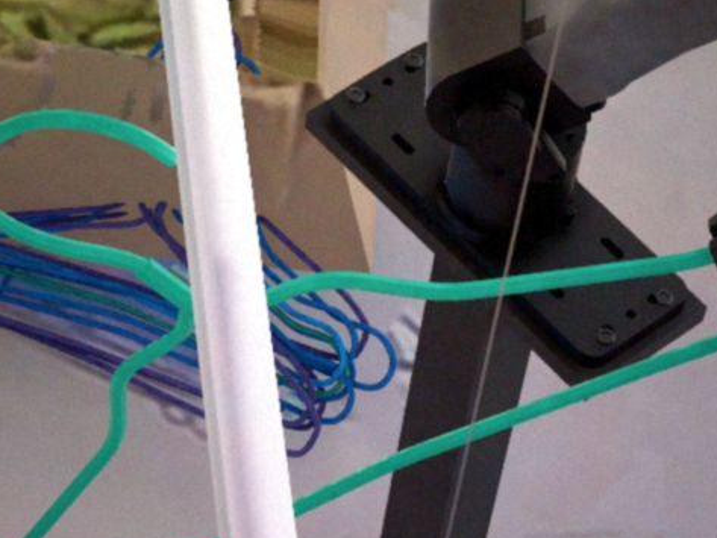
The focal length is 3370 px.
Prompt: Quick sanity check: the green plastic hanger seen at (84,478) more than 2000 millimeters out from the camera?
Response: No.

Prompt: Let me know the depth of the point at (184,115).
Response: 991 millimeters.

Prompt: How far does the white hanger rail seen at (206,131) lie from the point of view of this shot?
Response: 986 millimeters.

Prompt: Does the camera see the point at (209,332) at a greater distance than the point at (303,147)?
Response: No.

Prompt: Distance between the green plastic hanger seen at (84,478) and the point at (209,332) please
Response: 253 millimeters.

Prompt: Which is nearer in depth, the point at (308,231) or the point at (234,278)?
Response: The point at (234,278).

